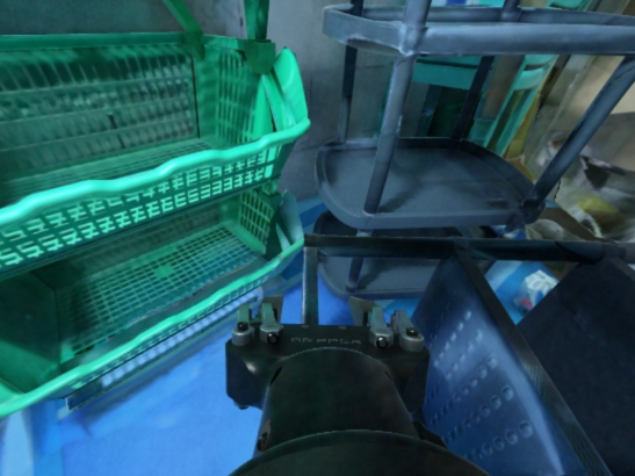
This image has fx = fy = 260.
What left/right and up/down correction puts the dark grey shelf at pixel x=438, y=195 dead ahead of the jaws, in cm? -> 25.8 centimetres to the right and 11.6 centimetres up, then it's aligned.
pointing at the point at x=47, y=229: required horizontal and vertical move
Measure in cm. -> Correction is 28.7 centimetres to the left and 5.8 centimetres up.
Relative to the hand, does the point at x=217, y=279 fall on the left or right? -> Left, judging by the image.
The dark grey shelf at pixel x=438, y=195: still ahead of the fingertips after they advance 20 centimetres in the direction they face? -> Yes
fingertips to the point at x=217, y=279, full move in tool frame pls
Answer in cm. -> Using the gripper's own axes, the move from the fingertips to the point at x=217, y=279 is 21.4 centimetres to the left, 6.8 centimetres down and 36.7 centimetres forward.
